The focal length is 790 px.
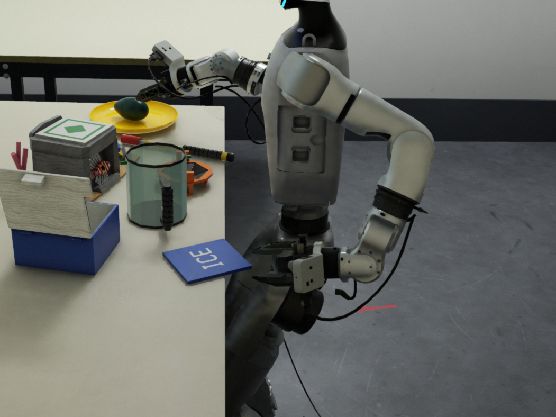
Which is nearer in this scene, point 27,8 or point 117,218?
point 117,218

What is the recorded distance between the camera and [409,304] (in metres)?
2.664

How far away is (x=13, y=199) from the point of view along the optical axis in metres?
1.166

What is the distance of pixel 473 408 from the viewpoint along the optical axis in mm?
2205

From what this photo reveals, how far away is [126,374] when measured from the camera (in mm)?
1019

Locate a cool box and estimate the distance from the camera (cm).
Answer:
[64, 212], 116.5 cm

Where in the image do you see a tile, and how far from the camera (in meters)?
[82,135], 1.459 meters

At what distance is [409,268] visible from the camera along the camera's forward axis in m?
2.875

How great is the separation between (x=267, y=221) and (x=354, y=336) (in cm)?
80.4

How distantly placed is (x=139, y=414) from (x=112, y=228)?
0.409 metres

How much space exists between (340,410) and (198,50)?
43.91 inches

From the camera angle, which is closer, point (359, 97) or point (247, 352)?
point (359, 97)

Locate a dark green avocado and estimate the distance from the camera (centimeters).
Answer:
[128,106], 179.5 centimeters

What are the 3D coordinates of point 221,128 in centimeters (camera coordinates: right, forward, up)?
(-13.1, 183.0, 18.5)

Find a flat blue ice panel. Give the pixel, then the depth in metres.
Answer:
(215, 265), 1.263 metres

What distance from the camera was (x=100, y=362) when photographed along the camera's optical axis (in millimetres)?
1039

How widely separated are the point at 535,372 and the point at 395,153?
4.703 feet

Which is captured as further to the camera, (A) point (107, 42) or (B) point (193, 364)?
(A) point (107, 42)

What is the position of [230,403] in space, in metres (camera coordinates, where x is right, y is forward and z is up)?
(-0.088, 1.476, -0.364)

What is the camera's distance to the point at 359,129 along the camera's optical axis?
3.921ft

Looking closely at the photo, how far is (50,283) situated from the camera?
3.949ft

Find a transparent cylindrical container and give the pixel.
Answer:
[145,180]
